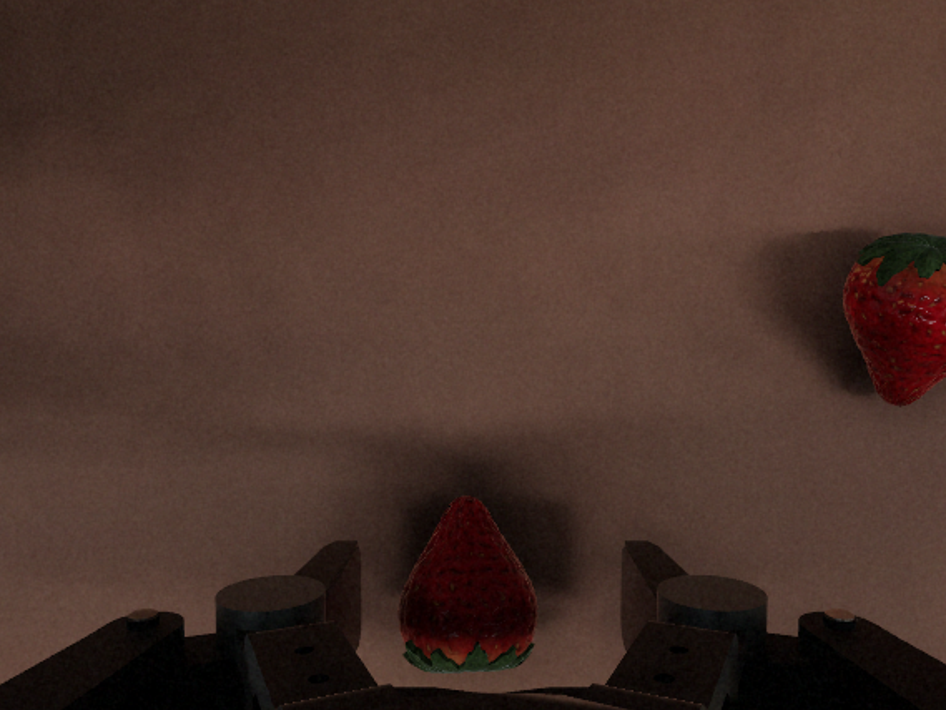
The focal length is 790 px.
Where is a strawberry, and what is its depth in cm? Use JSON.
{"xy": [469, 626], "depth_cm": 16.2}
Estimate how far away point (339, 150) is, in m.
0.190
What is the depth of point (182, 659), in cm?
12.3
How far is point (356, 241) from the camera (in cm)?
19.1
